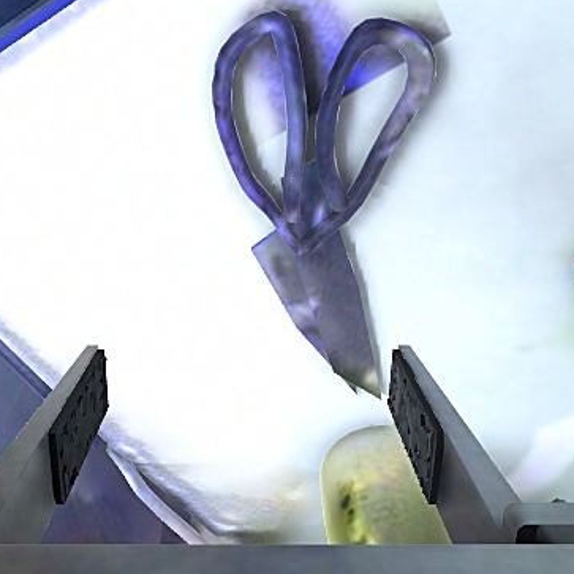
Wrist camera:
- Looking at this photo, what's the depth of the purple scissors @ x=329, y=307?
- 12.0 inches
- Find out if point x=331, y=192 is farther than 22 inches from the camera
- No
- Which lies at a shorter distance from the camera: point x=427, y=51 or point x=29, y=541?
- Point x=29, y=541
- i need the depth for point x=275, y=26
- 8.6 inches
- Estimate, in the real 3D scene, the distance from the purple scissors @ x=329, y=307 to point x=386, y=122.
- 3.9 inches
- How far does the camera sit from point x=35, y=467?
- 5.6 inches
